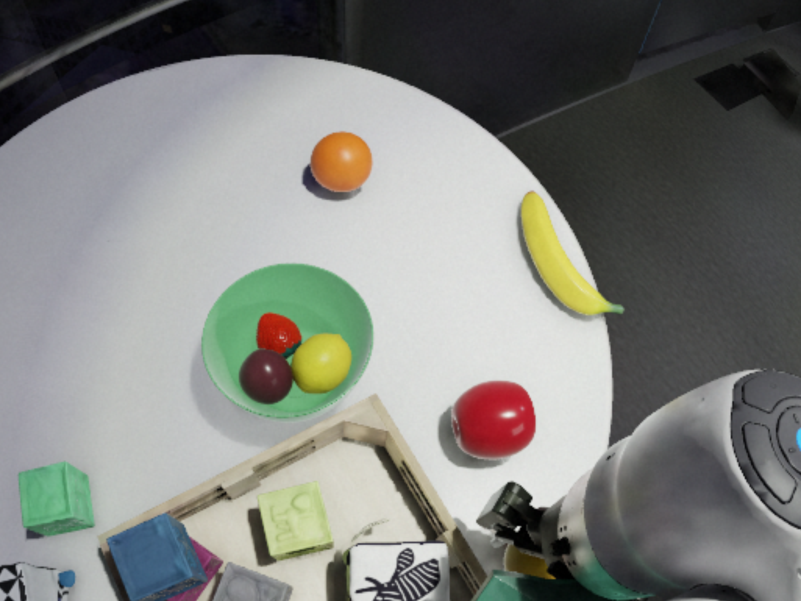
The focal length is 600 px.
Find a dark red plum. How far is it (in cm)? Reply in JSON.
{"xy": [266, 376], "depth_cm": 53.8}
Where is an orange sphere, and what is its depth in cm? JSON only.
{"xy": [338, 156], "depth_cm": 62.7}
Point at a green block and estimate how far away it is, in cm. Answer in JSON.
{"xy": [63, 503], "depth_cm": 50.2}
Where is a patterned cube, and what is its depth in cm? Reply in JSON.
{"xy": [11, 598], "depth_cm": 44.0}
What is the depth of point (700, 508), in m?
0.20
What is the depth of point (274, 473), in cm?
56.0
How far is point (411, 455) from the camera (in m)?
0.51
